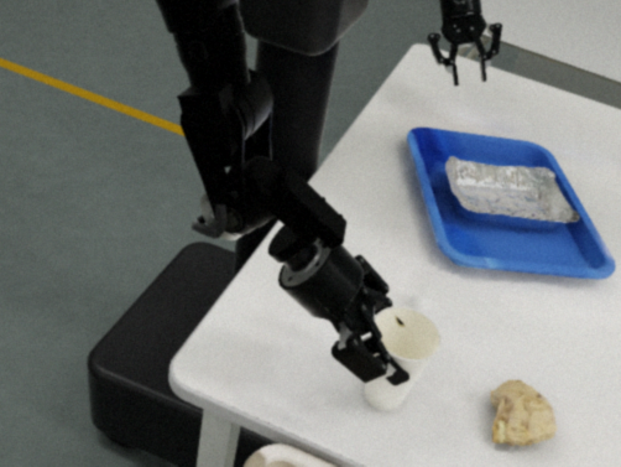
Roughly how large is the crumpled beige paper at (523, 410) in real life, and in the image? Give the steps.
True size ≈ 7.6 cm
Opposite edges: (523, 382), (525, 445)
Apparent size = √((525 - 523)² + (445 - 382)²) = 63 px
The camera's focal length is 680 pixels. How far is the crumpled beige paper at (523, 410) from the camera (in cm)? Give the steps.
Distance = focal length · true size / apparent size = 680 · 7.6 / 63 = 82.0 cm
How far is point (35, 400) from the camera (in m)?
1.56
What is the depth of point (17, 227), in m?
1.99
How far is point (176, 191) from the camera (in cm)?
226.5
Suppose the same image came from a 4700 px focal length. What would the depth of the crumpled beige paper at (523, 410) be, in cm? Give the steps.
Distance = focal length · true size / apparent size = 4700 · 7.6 / 63 = 567.0 cm
